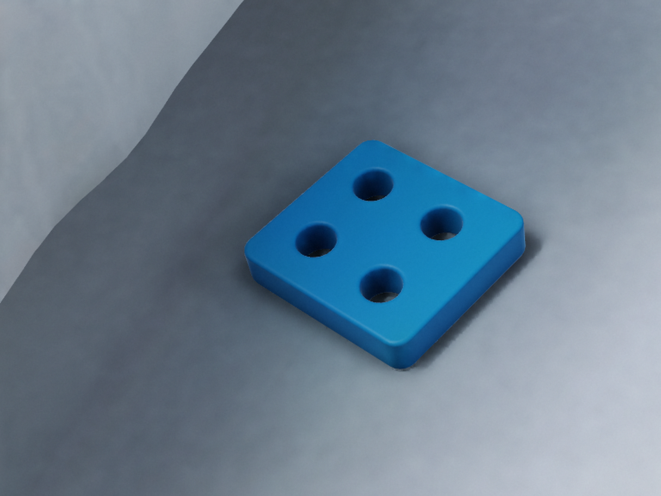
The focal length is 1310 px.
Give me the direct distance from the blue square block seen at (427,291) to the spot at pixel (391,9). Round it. 4 in
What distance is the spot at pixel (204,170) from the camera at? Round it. 13 in
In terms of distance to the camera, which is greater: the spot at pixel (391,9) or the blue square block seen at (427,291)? the spot at pixel (391,9)
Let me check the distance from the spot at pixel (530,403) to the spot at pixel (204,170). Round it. 4 in
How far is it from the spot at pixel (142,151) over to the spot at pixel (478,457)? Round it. 5 in
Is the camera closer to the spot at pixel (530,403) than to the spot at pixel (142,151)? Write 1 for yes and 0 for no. 1
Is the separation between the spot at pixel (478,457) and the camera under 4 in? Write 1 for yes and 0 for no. 0
